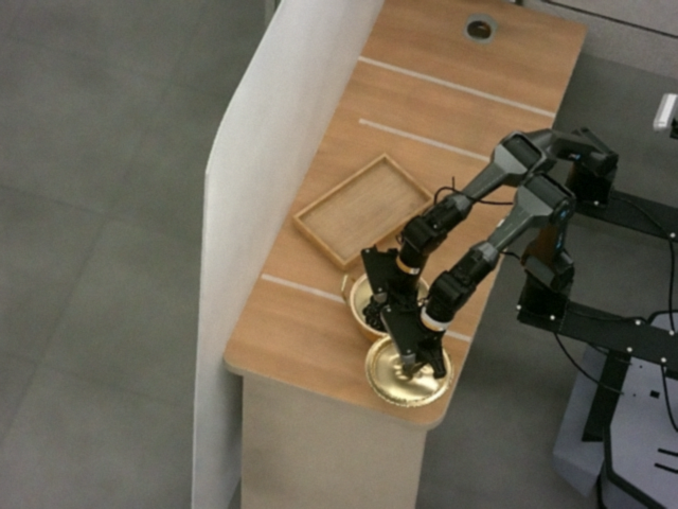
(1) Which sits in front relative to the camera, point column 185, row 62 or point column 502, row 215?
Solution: point column 502, row 215
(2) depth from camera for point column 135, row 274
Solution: 5.28 m
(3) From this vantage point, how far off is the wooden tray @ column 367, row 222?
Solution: 4.48 m
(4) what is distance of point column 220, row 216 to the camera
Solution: 3.84 m
